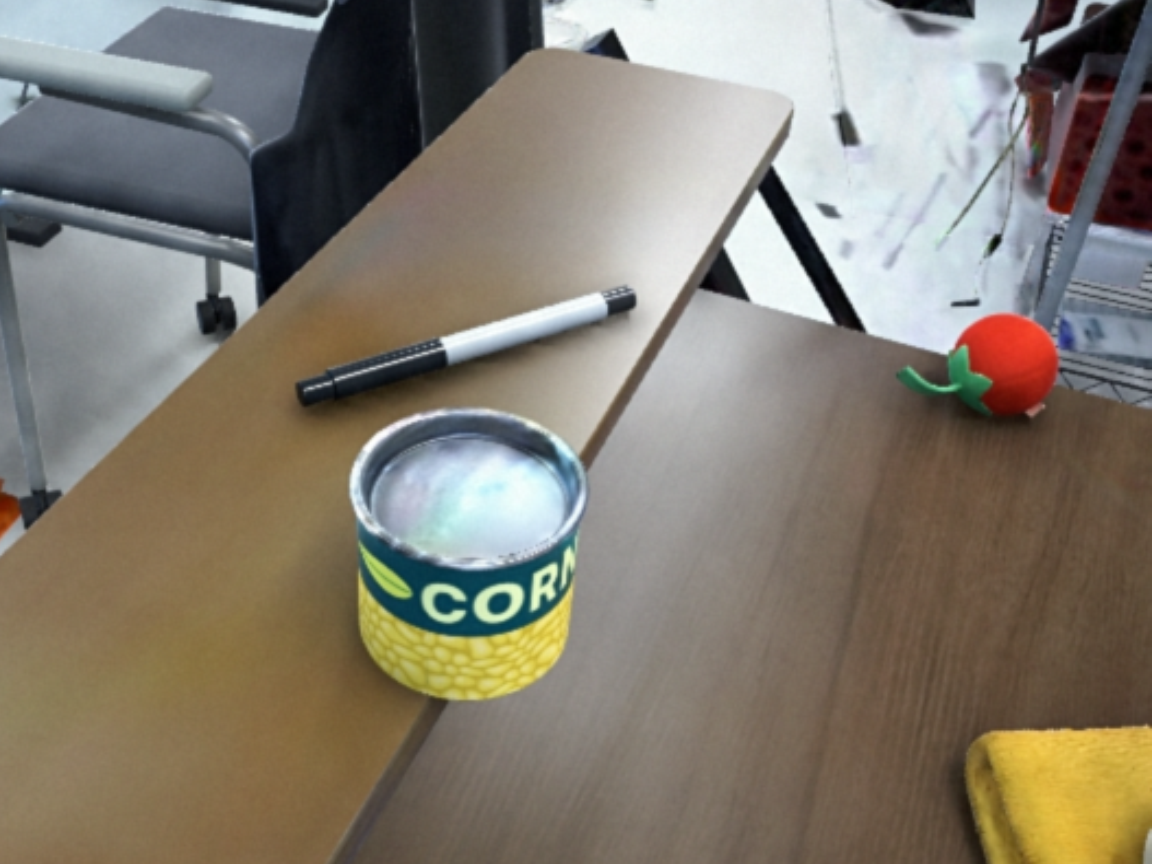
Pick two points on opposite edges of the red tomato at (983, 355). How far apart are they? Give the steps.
True size ≈ 4.9 cm
Endpoints: (967, 404), (997, 313)
Apparent size = √((997 − 967)² + (404 − 313)²) = 96 px
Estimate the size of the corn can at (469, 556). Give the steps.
True size ≈ 8.4 cm
Endpoints: (469, 406), (469, 699)
Apparent size = 699 − 406 = 293 px
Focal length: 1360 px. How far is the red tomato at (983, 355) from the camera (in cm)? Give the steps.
Depth = focal length × true size ÷ apparent size = 1360 × 4.9 ÷ 96 = 69.4 cm
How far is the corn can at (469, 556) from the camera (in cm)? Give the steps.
Depth = focal length × true size ÷ apparent size = 1360 × 8.4 ÷ 293 = 39.0 cm
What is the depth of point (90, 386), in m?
1.862
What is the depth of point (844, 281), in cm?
213.2
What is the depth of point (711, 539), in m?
0.626
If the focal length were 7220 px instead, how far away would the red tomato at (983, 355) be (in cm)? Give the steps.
Depth = focal length × true size ÷ apparent size = 7220 × 4.9 ÷ 96 = 368.5 cm
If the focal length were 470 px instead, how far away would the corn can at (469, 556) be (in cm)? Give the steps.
Depth = focal length × true size ÷ apparent size = 470 × 8.4 ÷ 293 = 13.5 cm
